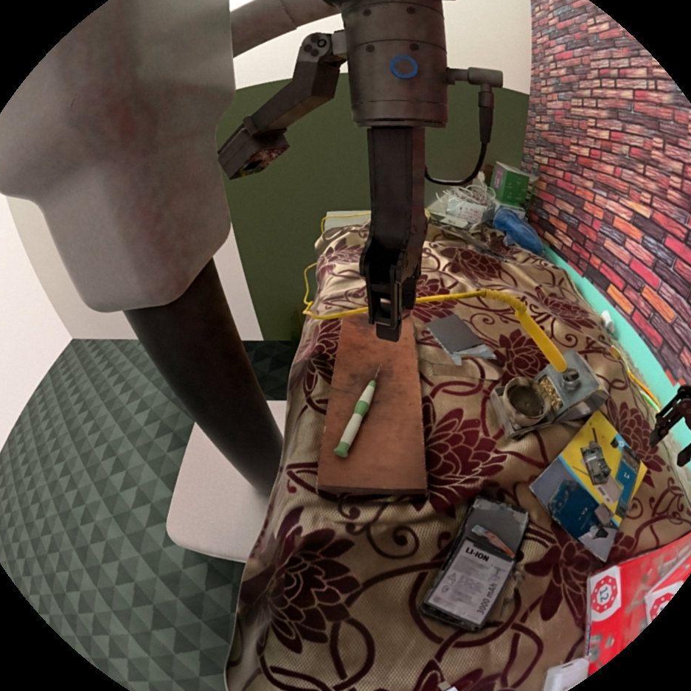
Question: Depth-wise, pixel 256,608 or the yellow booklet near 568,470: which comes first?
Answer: Pixel 256,608.

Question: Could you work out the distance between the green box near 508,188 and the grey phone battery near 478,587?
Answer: 97.8 cm.

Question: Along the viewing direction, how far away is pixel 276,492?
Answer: 32.3 cm.

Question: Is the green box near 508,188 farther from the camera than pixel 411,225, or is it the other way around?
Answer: The green box near 508,188.

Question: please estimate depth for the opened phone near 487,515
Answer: 22.9 cm.

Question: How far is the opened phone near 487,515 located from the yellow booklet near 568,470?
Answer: 12.8 cm.

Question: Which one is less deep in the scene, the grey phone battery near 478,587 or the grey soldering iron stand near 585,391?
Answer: The grey phone battery.

